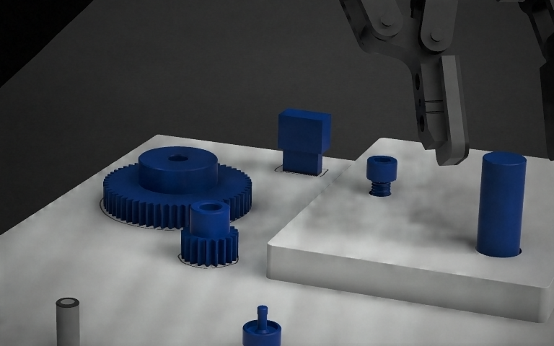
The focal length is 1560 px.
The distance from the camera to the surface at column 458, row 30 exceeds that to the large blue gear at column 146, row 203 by 15.2 inches.
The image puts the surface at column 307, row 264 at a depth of 22.7 inches.
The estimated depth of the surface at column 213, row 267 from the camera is 23.4 inches.
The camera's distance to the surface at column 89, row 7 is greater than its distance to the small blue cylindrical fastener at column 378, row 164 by 16.7 inches.
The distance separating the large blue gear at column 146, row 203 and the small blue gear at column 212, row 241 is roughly 1.9 inches.
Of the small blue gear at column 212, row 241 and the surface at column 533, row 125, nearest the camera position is the small blue gear at column 212, row 241.
